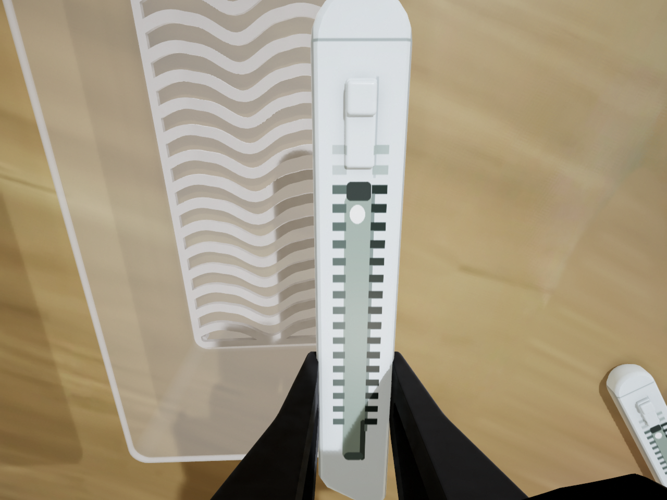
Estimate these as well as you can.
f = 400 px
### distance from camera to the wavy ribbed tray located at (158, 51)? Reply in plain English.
Looks like 168 mm.

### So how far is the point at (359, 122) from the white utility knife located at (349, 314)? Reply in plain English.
That's roughly 51 mm.

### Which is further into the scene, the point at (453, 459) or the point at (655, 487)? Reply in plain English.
Probably the point at (453, 459).

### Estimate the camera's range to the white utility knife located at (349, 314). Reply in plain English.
Depth: 111 mm.

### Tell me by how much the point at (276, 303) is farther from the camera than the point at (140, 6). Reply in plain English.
Depth difference is 46 mm.

